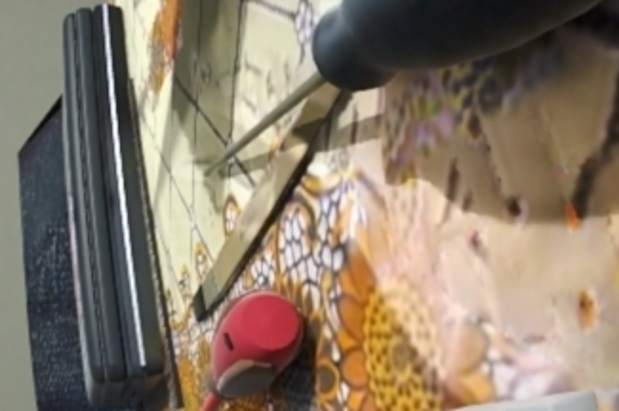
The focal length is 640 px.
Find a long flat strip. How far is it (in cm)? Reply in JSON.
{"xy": [298, 141], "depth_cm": 19.5}
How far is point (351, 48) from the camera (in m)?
0.115
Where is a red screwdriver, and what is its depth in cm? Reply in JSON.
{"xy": [271, 341], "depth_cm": 19.1}
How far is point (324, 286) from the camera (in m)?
0.191
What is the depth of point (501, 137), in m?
0.108
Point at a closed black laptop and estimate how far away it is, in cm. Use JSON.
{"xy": [80, 189], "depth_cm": 54.6}
